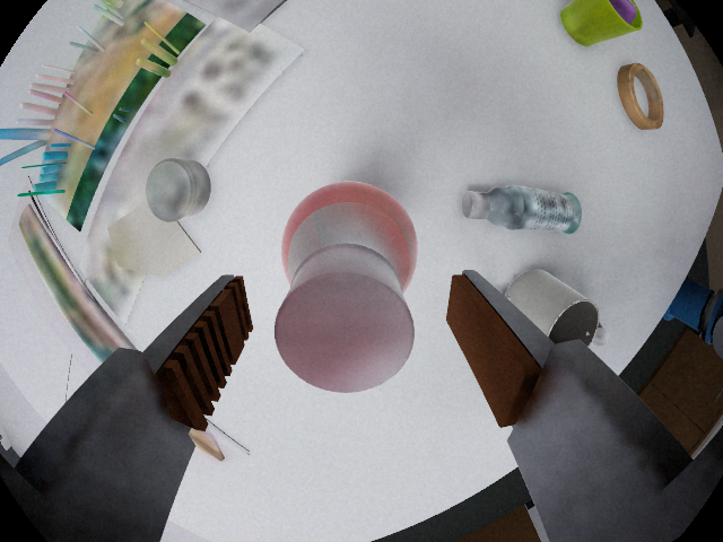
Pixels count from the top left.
what is distance of point x=278, y=173 to the camera
Maybe 25.3 cm.
Checking: how far is the long multicoloured strip located at x=78, y=303 from the tan ring located at x=626, y=85?
roughly 82.0 cm
Which is closer to where the photo was taken from, the clear small bottle located at x=564, y=219 or the long multicoloured strip located at x=78, y=303?
It's the clear small bottle.
Camera-to-tan ring located at x=626, y=85 range?
20.0 cm.
Which of these is closer to the viewer: point x=343, y=47 or point x=484, y=420?
Point x=343, y=47 is closer.
Which is closer: the small jar located at x=176, y=186, point x=497, y=254?
The small jar located at x=176, y=186.
what depth is point x=263, y=282 at
Around 28.5 cm.
